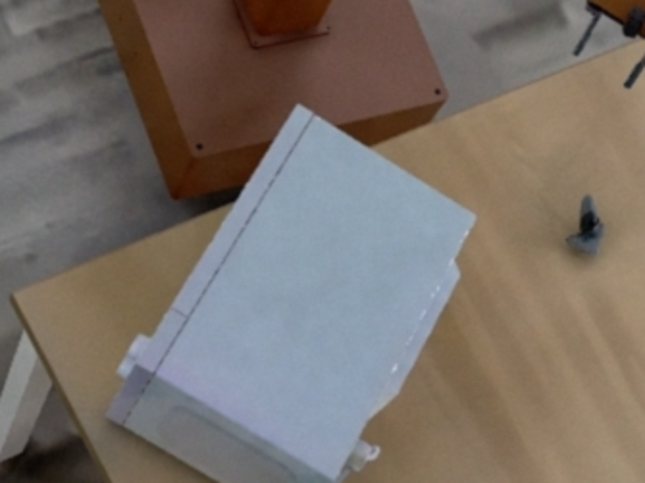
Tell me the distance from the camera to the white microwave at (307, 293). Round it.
2.3 metres.
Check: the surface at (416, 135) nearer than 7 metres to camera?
Yes.
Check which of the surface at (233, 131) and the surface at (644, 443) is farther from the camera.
The surface at (233, 131).
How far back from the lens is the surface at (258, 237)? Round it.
2.3 metres.
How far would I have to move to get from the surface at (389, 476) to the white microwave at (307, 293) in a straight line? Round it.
0.4 metres.
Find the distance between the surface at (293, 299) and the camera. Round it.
2.3 metres.
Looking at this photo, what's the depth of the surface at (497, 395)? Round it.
2.6 metres.
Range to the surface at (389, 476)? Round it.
2.5 metres.
